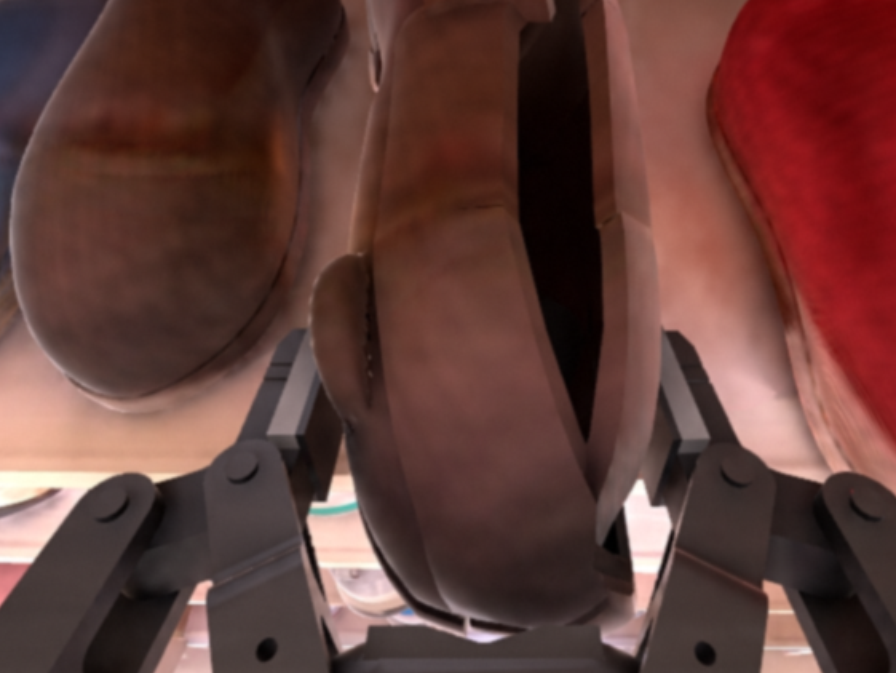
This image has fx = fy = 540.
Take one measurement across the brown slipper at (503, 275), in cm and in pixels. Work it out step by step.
True size ≈ 6.4 cm
Edge pixels: (317, 275), (658, 275)
Apparent size = 658 - 317 = 341 px
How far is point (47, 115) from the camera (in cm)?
17.6
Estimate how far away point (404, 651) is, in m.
0.07
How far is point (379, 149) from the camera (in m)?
0.14
